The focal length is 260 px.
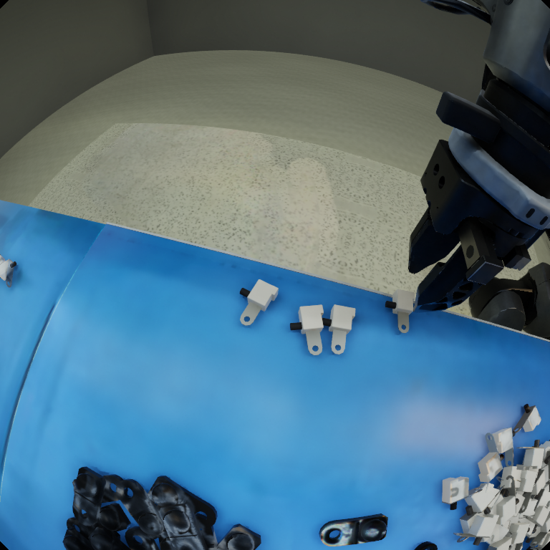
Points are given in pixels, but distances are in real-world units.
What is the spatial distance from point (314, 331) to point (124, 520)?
0.19 m

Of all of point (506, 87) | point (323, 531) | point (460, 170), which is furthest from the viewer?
point (323, 531)

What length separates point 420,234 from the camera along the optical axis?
144mm

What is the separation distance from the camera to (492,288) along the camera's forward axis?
13.59 inches

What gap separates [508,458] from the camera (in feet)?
0.38

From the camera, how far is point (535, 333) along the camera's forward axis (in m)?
0.31

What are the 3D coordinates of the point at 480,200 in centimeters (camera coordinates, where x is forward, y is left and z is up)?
(7.7, -7.9, 2.9)

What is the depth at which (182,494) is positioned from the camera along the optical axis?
11.1cm

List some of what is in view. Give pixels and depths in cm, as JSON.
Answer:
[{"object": "white blocky component", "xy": [452, 491], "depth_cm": 10.6}, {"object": "white insert", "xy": [398, 304], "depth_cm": 18.2}, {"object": "loose black housing", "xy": [374, 533], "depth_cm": 9.5}]

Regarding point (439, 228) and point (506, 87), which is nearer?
point (506, 87)

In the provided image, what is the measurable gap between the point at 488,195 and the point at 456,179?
0.58 inches

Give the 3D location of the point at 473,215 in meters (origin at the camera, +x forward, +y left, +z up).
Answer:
(0.083, -0.080, 0.024)

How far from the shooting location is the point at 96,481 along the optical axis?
0.327ft

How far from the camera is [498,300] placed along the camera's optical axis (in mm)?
320

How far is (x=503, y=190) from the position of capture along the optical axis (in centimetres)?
6.6

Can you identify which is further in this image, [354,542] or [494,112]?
[354,542]

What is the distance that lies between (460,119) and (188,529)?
22.4 centimetres

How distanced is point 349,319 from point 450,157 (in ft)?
0.40
